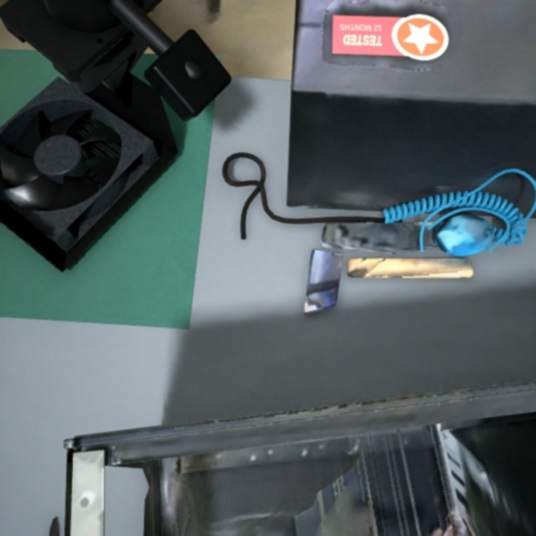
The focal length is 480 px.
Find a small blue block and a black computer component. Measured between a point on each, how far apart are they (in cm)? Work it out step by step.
Small blue block: pixel (327, 275), depth: about 41.1 cm
Black computer component: pixel (60, 196), depth: about 41.1 cm
Gap across the image: about 23.7 cm
Depth gap = 41.1 - 41.1 = 0.0 cm
Total distance = sqrt(gap across the image^2 + depth gap^2) = sqrt(23.7^2 + 0.0^2) = 23.7 cm
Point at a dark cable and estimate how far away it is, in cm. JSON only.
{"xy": [302, 220], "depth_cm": 43.0}
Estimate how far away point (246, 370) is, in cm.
39.1
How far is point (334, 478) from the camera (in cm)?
35.3
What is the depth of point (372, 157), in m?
0.361
